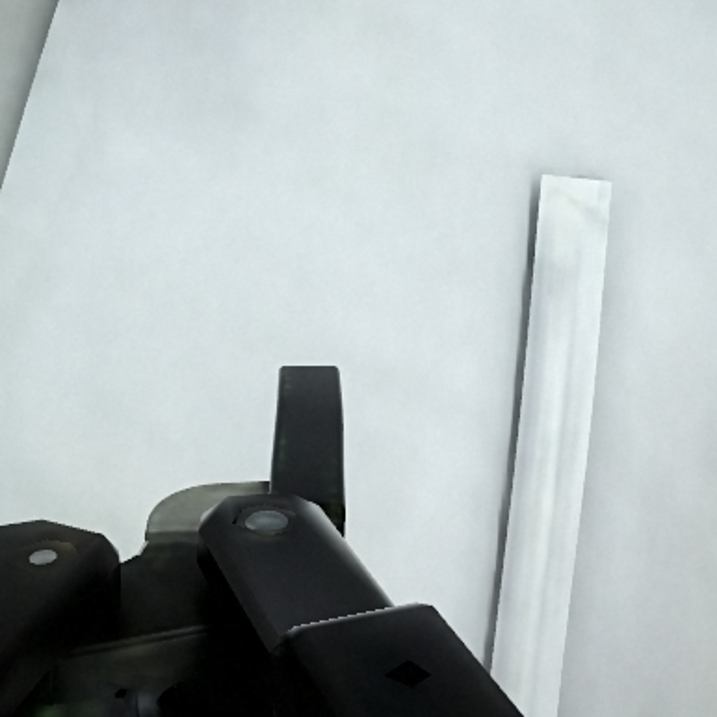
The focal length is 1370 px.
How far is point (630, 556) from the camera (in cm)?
27.1
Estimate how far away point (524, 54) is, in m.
0.271
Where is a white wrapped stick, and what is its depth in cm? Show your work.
Position in the image: (528, 662)
Edge pixels: (516, 446), (586, 454)
Size in the image = √((586 - 516)² + (454 - 446)²) = 70 px
Real size ≈ 1.4 cm
Distance from the camera = focal length · real size / size in the image = 1370 · 1.4 / 70 = 27.4 cm
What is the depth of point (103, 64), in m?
0.267
